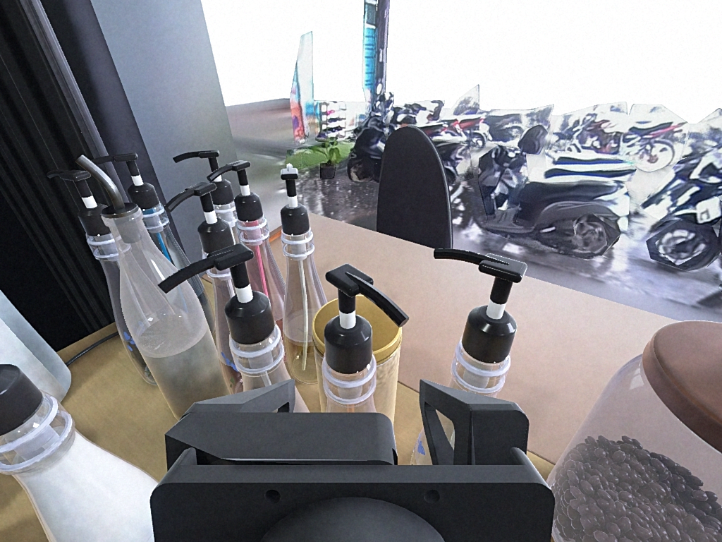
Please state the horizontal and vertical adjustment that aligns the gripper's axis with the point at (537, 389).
Right: 24.9 centimeters / down: 14.0 centimeters

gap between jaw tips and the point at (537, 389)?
~38.1 centimeters

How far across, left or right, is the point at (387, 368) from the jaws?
Right: 2.7 centimeters

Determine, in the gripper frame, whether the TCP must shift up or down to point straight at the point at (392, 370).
Down

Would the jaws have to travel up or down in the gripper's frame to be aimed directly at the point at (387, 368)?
Down

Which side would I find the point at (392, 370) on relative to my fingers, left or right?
Right

